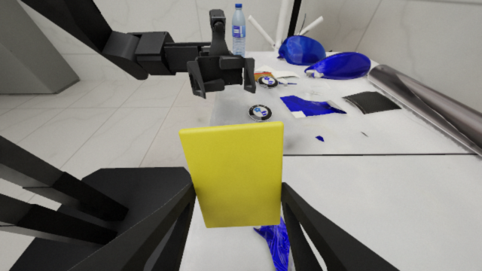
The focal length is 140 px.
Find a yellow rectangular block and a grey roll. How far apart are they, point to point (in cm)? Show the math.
Yellow rectangular block: at (239, 159), depth: about 10.2 cm
Grey roll: at (425, 98), depth: about 41.2 cm
Gap in the image plane: about 54.2 cm
Depth gap = 41.2 - 10.2 = 31.0 cm
Total distance = sqrt(gap in the image plane^2 + depth gap^2) = sqrt(54.2^2 + 31.0^2) = 62.4 cm
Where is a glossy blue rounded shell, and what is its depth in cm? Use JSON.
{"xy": [295, 52], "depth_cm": 70.8}
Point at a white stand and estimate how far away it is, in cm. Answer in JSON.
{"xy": [282, 16], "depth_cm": 79.7}
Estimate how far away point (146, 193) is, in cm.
74.6
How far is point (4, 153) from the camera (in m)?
0.328
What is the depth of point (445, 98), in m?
0.386
